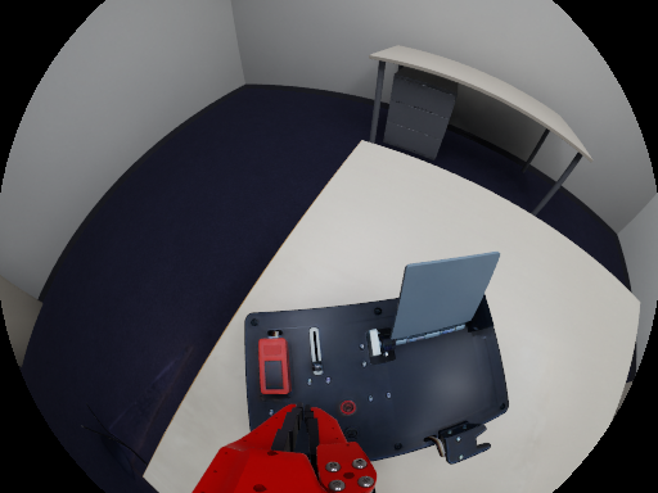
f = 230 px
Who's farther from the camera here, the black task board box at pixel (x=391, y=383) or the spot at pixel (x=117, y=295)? The spot at pixel (x=117, y=295)
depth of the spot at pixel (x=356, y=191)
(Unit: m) About 0.397 meters
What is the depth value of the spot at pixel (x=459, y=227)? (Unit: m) About 0.357 meters
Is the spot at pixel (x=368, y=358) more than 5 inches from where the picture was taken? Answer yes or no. Yes
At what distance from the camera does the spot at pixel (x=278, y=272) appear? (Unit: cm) About 31.7 centimeters
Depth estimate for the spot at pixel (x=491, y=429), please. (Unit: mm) About 186 millimeters
